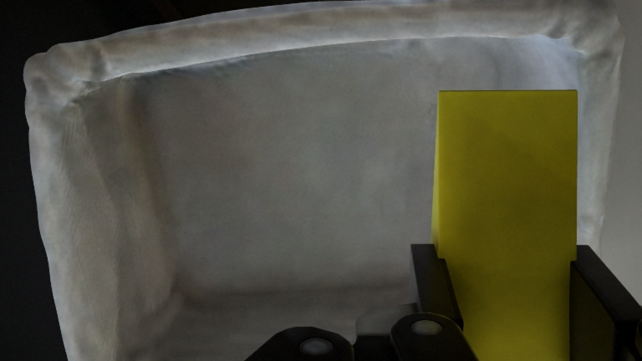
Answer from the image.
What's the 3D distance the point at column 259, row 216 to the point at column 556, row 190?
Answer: approx. 17.8cm
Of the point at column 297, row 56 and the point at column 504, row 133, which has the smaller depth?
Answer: the point at column 504, row 133
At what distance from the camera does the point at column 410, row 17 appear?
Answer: approx. 20.6cm
